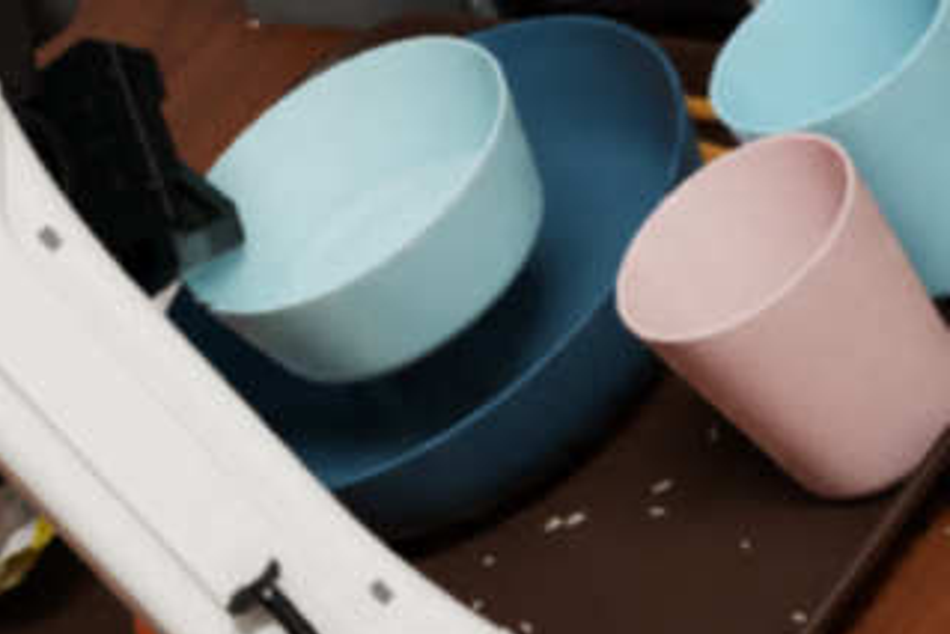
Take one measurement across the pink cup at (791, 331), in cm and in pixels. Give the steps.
Real size ~ 6.8 cm
Opposite edges: (720, 410), (888, 226)
Apparent size = sqrt((888 - 720)**2 + (410 - 226)**2) = 249 px
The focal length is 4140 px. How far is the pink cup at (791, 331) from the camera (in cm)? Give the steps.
Depth = focal length * real size / apparent size = 4140 * 6.8 / 249 = 113.1 cm
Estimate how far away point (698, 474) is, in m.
1.221
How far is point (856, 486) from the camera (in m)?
1.156
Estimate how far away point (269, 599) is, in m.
0.863
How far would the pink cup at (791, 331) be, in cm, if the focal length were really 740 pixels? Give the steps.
Depth = focal length * real size / apparent size = 740 * 6.8 / 249 = 20.2 cm
